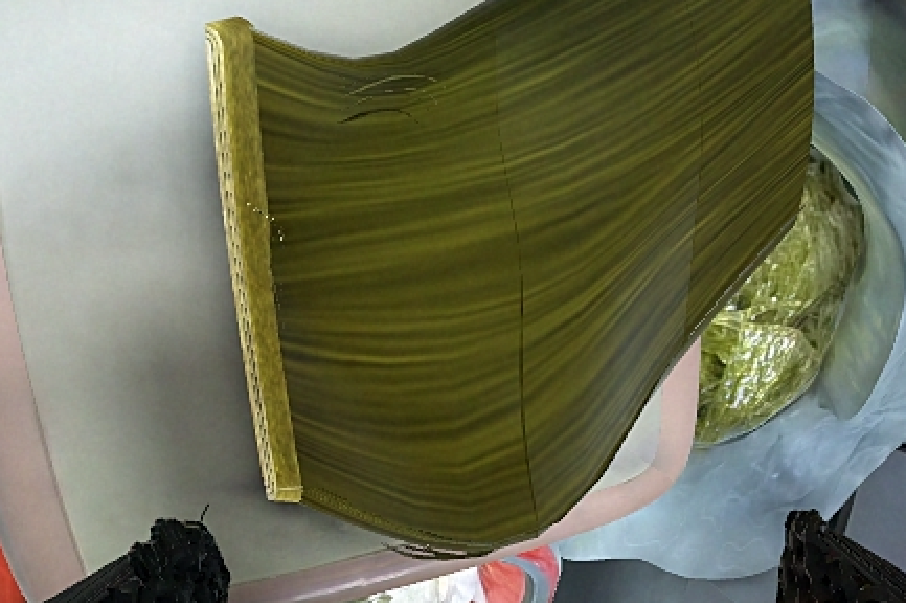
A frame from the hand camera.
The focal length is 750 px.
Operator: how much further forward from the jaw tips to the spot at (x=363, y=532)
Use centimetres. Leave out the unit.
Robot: 11.5
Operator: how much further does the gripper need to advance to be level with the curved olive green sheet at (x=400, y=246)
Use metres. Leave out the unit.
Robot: 0.086
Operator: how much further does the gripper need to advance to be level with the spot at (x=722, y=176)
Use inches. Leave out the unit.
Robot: 5.2
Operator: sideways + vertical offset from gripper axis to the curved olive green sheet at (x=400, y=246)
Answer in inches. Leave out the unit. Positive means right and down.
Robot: -0.9, -0.5
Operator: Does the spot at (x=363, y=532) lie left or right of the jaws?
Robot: left
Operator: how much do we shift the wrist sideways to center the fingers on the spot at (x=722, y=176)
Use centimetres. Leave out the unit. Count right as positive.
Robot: 6.4
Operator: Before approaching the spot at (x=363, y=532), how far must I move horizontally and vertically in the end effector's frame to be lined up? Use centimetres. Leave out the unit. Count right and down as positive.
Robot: -4.5, 10.2
